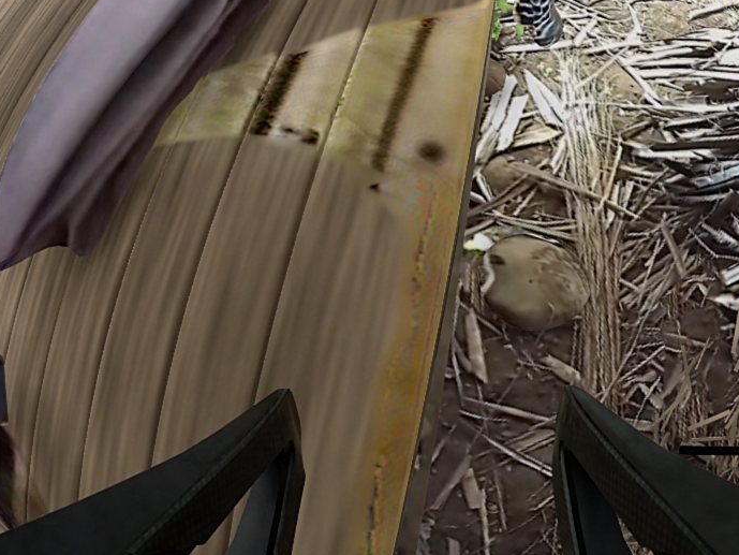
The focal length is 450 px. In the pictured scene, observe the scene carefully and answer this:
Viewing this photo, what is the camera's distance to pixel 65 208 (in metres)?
0.179

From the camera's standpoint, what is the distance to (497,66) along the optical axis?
797mm

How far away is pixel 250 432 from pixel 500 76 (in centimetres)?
87.3

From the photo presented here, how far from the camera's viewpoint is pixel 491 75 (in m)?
0.787

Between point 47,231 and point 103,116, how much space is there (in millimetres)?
61

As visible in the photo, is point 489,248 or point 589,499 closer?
point 589,499

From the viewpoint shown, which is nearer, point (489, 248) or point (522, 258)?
point (522, 258)

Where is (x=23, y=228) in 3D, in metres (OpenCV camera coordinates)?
(-0.163, -0.017, 0.166)

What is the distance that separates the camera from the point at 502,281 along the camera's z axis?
0.682 m

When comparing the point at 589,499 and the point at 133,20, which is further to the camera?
the point at 133,20

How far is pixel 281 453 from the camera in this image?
0.307 feet

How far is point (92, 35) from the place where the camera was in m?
0.161

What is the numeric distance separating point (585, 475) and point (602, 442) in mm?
22

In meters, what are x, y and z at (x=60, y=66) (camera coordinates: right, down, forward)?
(-0.150, -0.093, 0.160)

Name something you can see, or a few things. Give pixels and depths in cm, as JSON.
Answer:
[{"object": "brown rock", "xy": [523, 289], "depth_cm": 65.9}]

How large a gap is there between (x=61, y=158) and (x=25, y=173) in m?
0.021

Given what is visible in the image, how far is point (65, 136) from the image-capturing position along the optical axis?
0.166 meters

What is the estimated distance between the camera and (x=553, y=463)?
88 mm
